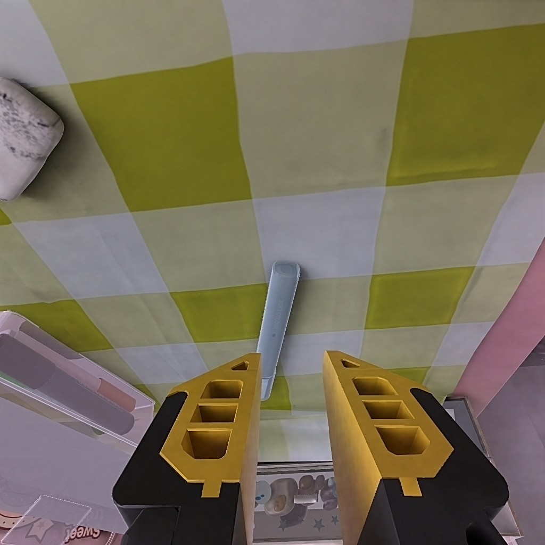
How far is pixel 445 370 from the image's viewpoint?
10.82 inches

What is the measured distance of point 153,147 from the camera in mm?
138

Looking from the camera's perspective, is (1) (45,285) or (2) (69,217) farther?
(1) (45,285)

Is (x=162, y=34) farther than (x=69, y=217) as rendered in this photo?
No

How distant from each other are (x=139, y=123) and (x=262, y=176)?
0.166 feet

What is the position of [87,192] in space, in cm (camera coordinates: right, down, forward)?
(-7.9, -3.4, 15.2)

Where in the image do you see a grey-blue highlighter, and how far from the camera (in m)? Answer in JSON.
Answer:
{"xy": [275, 331], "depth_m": 0.211}

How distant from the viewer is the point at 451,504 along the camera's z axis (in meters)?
0.069

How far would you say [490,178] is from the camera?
0.492 feet

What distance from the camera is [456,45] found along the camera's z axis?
0.376 feet

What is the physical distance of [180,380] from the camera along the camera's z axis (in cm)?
28.0

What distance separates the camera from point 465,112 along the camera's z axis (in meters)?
0.130

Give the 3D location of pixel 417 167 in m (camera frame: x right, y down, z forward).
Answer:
(0.060, -0.043, 0.147)

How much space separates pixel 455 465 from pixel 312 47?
0.403ft

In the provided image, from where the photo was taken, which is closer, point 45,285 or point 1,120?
point 1,120

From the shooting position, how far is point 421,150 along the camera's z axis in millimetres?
141

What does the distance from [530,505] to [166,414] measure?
1.548 feet

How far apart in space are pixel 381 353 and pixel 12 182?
0.763 ft
